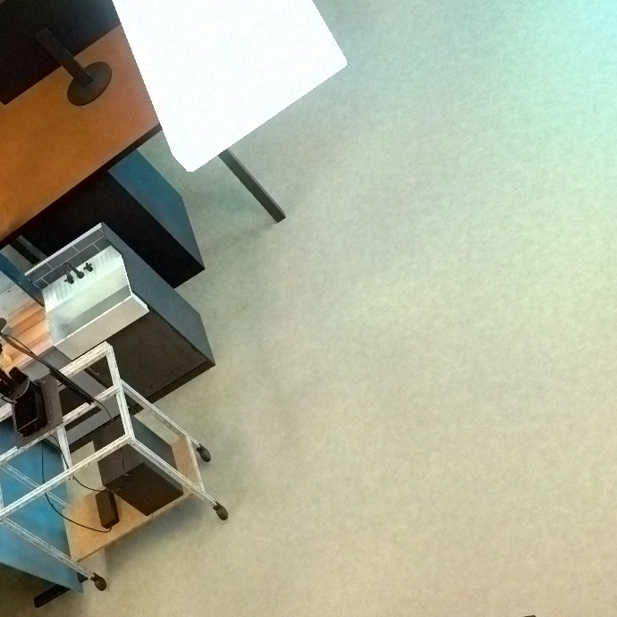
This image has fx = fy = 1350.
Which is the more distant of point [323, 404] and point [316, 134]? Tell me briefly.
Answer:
Checking point [323, 404] against point [316, 134], the farther from the camera turns out to be point [316, 134].
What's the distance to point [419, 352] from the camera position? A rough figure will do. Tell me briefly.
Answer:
In camera coordinates, point [419, 352] has a depth of 458 cm.
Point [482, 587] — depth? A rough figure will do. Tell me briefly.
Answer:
From the viewpoint of this photo, point [482, 587] is 400 cm away.
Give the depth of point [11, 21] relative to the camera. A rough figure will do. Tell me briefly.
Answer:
In this image, the depth of point [11, 21] is roughly 480 cm.
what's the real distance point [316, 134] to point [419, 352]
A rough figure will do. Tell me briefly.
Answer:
Straight-line distance, point [316, 134] to point [419, 352]: 122 cm.
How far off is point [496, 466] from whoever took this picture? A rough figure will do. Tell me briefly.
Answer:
From where the picture was taken, point [496, 466] is about 420 cm away.
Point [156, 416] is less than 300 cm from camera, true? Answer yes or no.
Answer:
no
